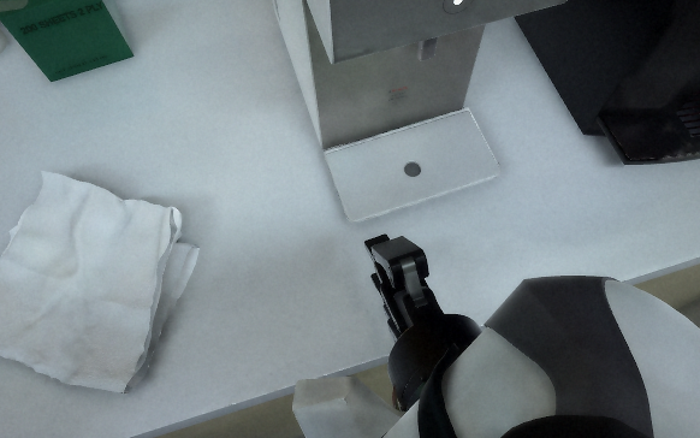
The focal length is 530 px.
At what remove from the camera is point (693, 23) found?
47.6 cm

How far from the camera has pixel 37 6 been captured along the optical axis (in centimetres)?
60.5

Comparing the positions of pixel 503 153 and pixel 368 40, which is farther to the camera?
pixel 503 153

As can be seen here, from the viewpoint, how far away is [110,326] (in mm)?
544

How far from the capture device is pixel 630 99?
0.573 metres

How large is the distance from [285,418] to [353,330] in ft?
1.173

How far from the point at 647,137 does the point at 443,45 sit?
0.255m

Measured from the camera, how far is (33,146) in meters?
0.658

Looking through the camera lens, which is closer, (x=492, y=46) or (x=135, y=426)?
(x=135, y=426)

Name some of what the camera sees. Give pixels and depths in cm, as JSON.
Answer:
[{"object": "green tissue box", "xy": [79, 41], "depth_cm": 66.4}, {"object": "drip tray", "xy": [390, 170], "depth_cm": 60.3}, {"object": "white towel", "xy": [113, 272], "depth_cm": 56.9}]

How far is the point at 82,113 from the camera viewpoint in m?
0.677

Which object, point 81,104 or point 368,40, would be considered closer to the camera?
point 368,40

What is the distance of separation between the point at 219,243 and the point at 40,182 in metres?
0.241

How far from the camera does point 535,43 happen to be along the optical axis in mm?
685

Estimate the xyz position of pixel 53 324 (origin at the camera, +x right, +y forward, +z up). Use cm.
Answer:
(-30.6, 54.6, -10.9)

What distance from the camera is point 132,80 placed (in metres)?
0.698

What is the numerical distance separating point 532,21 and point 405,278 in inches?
18.19

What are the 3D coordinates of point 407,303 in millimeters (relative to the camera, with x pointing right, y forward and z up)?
(40, 373, -59)
